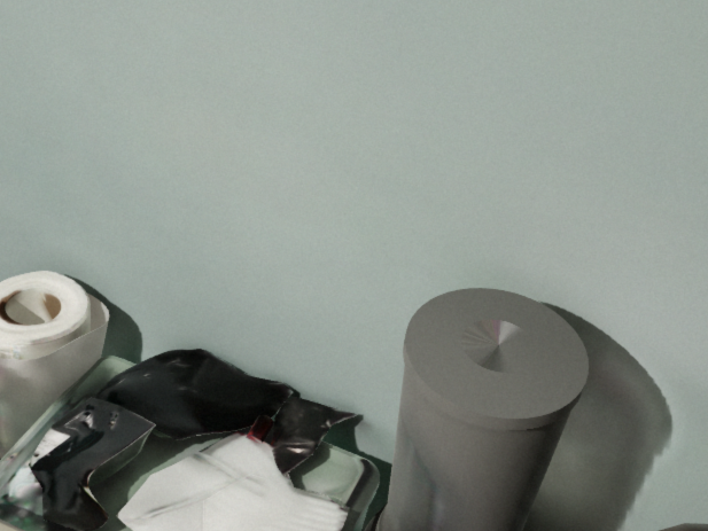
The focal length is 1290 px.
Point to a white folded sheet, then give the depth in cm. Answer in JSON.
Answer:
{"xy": [261, 512], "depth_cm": 121.4}

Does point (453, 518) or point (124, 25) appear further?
point (124, 25)

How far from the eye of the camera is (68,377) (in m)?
1.32

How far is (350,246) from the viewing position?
119.4 centimetres

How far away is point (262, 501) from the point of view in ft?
4.02

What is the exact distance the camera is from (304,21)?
1.07 m

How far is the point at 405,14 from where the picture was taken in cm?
103.1

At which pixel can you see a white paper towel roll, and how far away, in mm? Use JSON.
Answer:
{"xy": [44, 338], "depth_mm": 1287}

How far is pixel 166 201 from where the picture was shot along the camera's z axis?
4.125 ft

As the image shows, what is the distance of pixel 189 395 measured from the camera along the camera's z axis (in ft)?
4.26

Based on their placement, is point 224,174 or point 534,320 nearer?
point 534,320

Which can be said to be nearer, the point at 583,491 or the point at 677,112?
the point at 677,112

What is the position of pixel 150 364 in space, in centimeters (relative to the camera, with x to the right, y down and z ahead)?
(-20.5, 10.0, 133.3)

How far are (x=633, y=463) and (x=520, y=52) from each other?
0.42 m

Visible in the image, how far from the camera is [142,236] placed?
129.8cm

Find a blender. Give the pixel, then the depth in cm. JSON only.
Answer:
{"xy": [522, 392], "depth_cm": 99.3}

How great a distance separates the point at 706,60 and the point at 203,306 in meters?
0.59

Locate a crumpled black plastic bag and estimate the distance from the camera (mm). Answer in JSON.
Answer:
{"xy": [106, 427], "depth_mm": 1243}

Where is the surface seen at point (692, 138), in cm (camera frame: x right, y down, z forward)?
(26.2, -9.9, 98.8)

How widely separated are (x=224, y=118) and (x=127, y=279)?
0.25 metres

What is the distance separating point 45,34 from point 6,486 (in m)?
0.42
